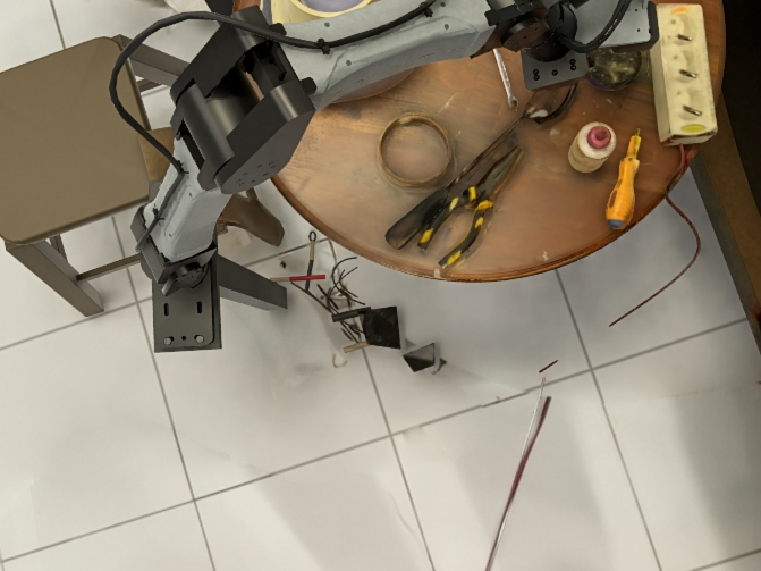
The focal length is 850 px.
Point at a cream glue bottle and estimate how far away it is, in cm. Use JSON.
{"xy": [595, 156], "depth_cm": 93.2}
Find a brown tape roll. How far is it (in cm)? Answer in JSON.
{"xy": [392, 124], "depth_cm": 101.3}
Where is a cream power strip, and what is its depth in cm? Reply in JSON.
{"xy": [676, 55], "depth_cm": 97.7}
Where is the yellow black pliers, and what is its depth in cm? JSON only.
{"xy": [479, 199], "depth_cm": 100.0}
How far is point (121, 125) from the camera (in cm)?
128.7
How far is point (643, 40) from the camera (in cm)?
80.8
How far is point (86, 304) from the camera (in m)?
1.65
